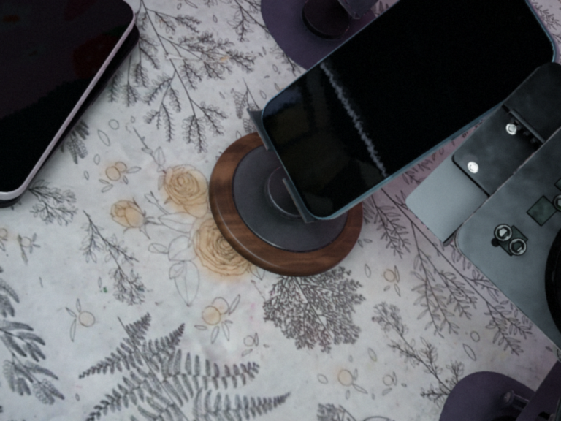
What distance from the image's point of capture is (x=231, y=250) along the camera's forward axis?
20.33 inches

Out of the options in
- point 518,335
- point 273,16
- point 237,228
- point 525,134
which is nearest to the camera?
point 525,134

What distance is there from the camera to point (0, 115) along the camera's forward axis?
48.5 centimetres

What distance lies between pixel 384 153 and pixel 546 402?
0.145m

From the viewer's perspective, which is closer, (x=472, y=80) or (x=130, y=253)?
(x=472, y=80)

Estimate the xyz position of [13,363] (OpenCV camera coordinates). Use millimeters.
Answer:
(-131, 75, 448)

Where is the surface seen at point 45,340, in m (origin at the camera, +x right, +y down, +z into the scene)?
(-0.117, 0.065, 0.458)

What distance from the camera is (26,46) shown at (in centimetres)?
50.7

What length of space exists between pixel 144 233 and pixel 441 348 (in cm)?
18.4

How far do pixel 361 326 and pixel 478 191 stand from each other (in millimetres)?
225

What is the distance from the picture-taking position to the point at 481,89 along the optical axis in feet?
1.384

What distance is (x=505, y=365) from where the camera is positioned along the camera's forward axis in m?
0.542

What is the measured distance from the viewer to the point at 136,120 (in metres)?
0.534

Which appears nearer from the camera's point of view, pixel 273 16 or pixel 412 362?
pixel 412 362

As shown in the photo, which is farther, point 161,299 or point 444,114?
point 161,299

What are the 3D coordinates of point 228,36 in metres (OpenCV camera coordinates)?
(-0.033, -0.111, 0.585)

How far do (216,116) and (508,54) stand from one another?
7.83 inches

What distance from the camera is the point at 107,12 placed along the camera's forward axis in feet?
1.745

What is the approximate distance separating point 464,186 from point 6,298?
0.842 ft

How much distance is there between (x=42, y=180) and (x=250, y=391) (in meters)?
0.160

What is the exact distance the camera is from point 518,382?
53.8 cm

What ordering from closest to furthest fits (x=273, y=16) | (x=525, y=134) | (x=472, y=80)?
(x=525, y=134) → (x=472, y=80) → (x=273, y=16)

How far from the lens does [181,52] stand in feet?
1.860
